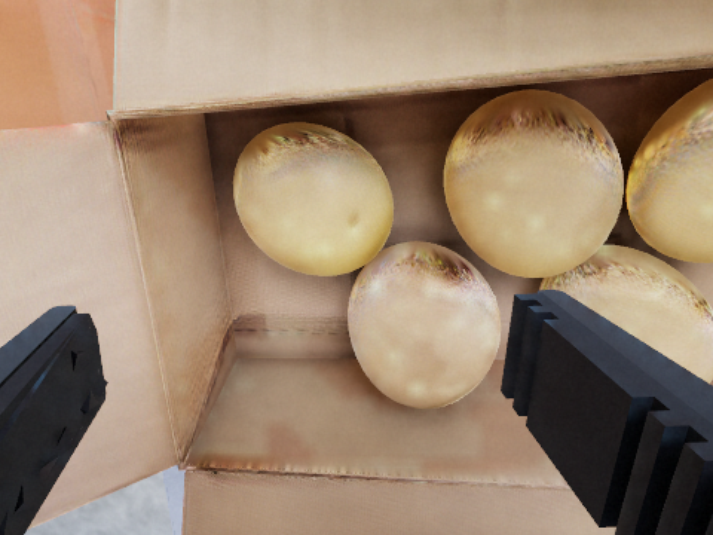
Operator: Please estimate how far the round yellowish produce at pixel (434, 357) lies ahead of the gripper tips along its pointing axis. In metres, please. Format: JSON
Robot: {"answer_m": 0.068}
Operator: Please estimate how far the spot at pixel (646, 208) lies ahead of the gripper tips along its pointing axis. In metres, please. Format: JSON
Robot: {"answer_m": 0.079}
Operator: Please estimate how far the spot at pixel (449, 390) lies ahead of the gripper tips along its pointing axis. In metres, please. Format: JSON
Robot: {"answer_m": 0.068}
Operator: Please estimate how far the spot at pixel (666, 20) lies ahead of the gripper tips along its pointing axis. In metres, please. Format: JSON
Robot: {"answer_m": 0.044}
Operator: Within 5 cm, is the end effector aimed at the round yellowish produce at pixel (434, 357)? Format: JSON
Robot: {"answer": false}
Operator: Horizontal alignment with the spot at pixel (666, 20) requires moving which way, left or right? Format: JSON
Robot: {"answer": "right"}
